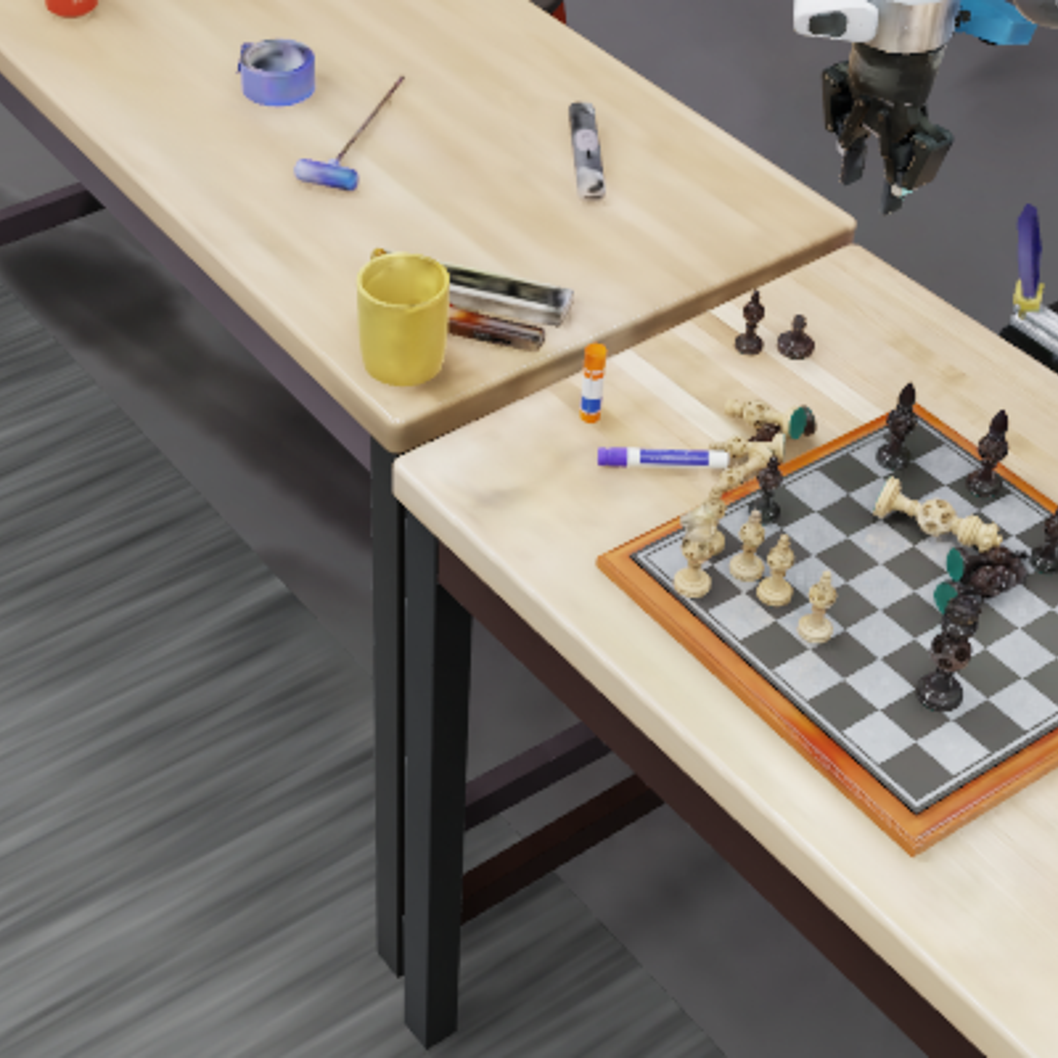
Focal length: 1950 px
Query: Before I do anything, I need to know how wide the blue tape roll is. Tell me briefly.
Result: Around 9 cm, I'd say.
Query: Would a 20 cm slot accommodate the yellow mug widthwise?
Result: yes
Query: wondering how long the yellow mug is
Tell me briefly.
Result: Roughly 13 cm.
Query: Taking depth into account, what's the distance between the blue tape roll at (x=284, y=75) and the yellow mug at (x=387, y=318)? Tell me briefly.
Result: Best guess: 53 cm.
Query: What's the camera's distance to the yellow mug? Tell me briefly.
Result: Around 181 cm.
